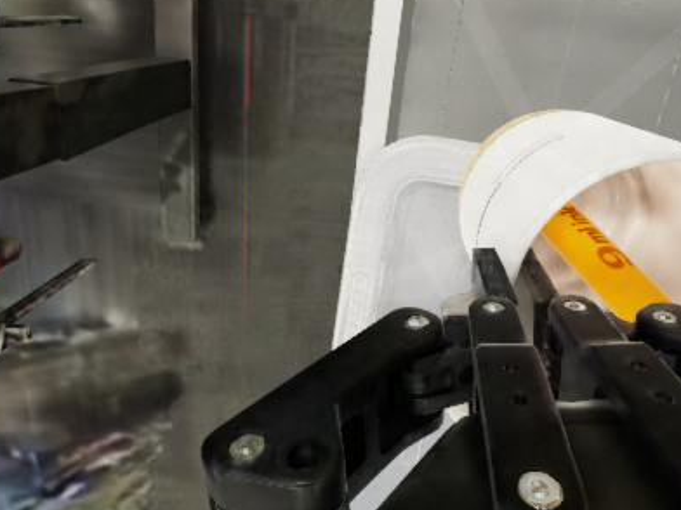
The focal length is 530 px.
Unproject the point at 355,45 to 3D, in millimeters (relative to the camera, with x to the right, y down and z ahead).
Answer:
(29, -380, 933)

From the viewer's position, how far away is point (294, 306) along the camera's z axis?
116.5 cm

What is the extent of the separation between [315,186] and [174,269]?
0.35m

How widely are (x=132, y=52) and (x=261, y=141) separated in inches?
10.85

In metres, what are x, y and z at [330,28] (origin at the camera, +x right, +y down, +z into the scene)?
(-0.015, -0.407, 0.926)

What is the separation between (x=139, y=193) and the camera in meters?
1.10

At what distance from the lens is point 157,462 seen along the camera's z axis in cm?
138.0

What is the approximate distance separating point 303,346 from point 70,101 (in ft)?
2.43

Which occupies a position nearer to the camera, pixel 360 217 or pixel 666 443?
pixel 666 443

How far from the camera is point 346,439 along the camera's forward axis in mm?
115

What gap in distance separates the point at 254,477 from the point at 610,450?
56 mm

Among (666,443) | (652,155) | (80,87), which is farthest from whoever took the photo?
(80,87)

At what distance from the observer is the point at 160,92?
813 mm

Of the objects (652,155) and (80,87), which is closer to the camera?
(652,155)

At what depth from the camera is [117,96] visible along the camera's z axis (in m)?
0.69

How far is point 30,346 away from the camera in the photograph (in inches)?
50.26

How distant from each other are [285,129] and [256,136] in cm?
5.9

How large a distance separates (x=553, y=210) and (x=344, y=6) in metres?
0.88

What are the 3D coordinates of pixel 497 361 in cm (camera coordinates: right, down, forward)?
(2.9, 1.9, 9.8)

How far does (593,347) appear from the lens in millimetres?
99

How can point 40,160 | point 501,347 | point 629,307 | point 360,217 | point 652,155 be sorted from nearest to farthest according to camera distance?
point 501,347
point 652,155
point 629,307
point 360,217
point 40,160

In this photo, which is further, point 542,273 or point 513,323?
point 542,273

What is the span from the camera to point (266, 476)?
8.4cm
